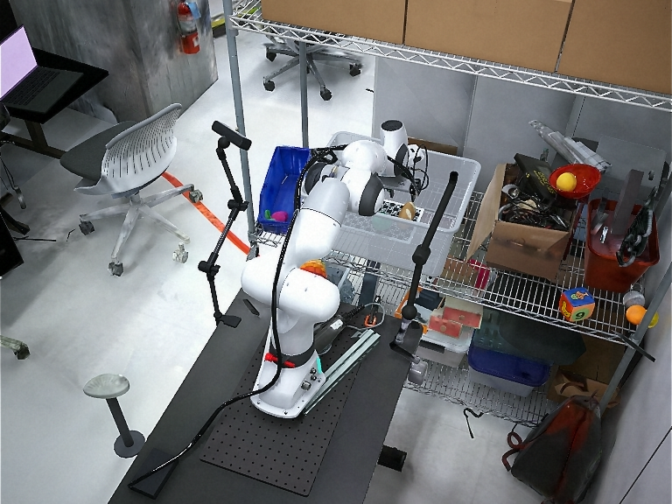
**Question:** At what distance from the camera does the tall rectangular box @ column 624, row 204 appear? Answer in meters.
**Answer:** 2.11m

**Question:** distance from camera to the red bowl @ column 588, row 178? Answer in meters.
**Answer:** 2.19m

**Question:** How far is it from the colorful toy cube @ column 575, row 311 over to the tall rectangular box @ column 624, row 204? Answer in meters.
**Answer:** 0.37m

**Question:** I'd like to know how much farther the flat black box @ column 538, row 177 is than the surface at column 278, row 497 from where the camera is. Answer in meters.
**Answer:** 0.53m

